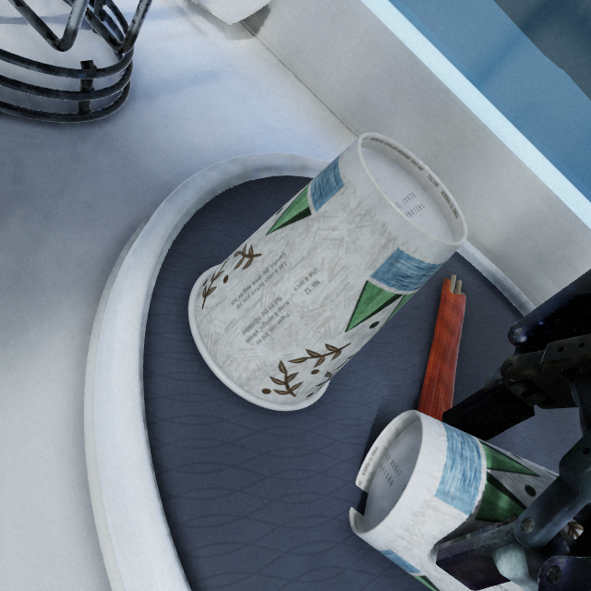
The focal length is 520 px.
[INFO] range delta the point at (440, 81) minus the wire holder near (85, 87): 20.9 centimetres.
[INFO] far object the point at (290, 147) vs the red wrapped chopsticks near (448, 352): The point at (290, 147).
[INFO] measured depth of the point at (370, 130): 57.0 centimetres.
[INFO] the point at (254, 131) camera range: 44.6 centimetres.
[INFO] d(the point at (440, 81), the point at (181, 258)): 37.3 centimetres.
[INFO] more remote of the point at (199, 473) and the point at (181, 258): The point at (181, 258).
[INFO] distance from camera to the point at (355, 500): 24.7 centimetres.
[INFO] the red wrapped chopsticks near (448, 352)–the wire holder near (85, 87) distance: 29.0 centimetres.
